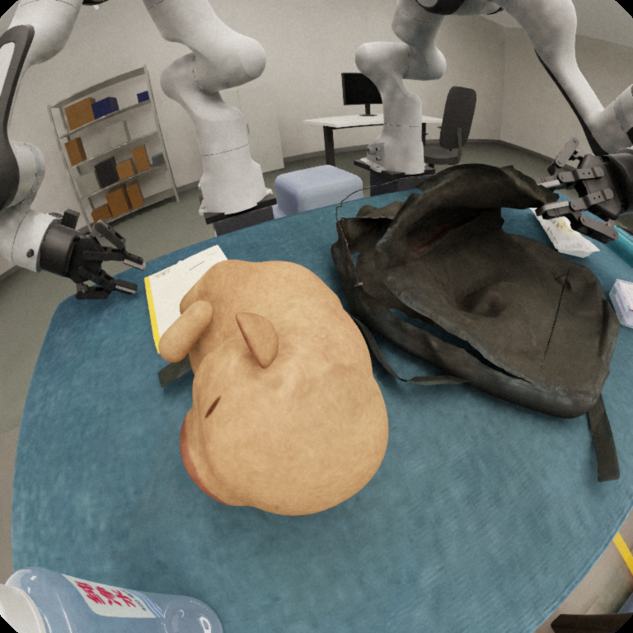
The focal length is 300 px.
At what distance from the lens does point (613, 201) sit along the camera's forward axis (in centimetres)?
20.2

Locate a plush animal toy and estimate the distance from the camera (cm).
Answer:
(278,355), 12.7 cm

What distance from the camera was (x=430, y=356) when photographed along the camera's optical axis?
0.907ft

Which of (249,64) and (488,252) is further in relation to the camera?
(249,64)

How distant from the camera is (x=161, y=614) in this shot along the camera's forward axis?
83mm

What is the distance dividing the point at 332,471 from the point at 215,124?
2.076ft

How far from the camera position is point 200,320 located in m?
0.17

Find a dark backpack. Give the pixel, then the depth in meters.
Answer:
(465,278), 0.322 meters

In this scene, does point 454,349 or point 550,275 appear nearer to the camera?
point 454,349

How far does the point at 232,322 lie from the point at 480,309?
24.7 centimetres

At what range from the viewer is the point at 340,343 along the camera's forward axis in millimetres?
149

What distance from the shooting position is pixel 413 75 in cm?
58.6

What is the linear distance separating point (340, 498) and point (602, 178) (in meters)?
0.41

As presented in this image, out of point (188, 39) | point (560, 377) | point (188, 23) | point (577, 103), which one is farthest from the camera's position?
point (188, 39)

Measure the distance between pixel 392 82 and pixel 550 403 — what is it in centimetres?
78.1

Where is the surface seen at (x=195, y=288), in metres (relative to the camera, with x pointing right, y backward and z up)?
(-0.094, -0.220, 0.022)

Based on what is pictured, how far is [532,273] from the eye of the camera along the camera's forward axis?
321mm

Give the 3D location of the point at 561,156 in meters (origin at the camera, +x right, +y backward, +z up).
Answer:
(0.272, -0.219, 0.178)

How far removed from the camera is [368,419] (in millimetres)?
125
